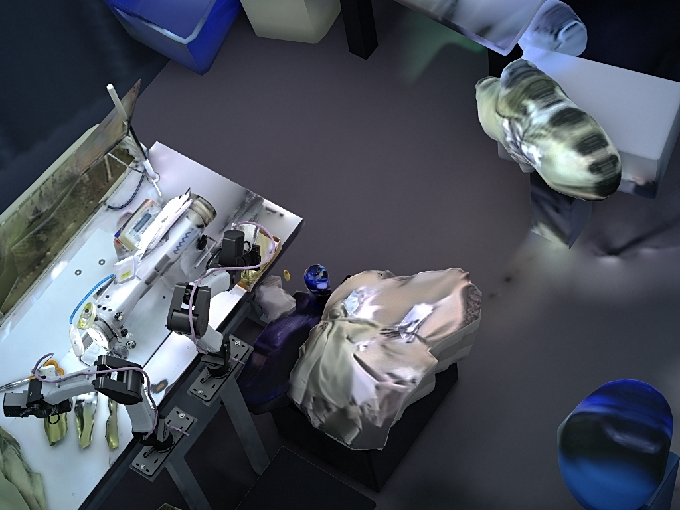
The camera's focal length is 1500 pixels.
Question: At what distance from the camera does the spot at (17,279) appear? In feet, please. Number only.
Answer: 14.9

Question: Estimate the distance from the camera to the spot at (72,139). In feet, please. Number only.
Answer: 18.4

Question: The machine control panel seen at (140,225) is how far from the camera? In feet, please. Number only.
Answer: 13.6

